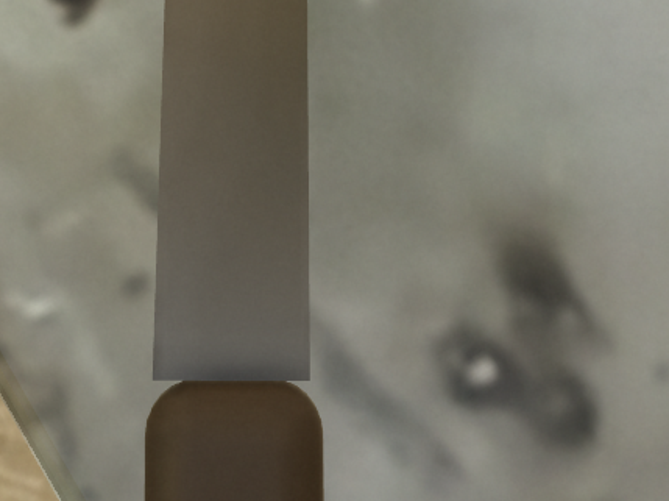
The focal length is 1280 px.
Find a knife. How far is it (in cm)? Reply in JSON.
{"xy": [239, 389], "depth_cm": 9.9}
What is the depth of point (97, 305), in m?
0.197
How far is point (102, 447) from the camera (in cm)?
19.6
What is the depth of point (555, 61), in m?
0.200
